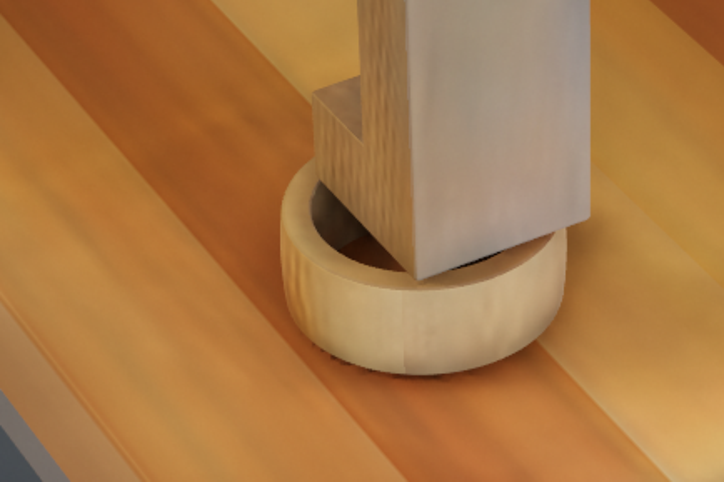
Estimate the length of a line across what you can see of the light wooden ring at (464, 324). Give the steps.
Physical size ≈ 3.9 cm
Edge pixels: (280, 245), (550, 322)
Size in pixels = √((550 - 280)² + (322 - 245)²) = 281 px
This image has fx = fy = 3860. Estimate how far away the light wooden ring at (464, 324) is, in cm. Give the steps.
Distance = focal length · physical size / size in pixels = 3860 · 3.9 / 281 = 53.6 cm
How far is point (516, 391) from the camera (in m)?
0.534
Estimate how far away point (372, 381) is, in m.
0.536
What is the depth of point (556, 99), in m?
0.524
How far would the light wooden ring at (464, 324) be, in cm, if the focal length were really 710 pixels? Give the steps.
Distance = focal length · physical size / size in pixels = 710 · 3.9 / 281 = 9.9 cm
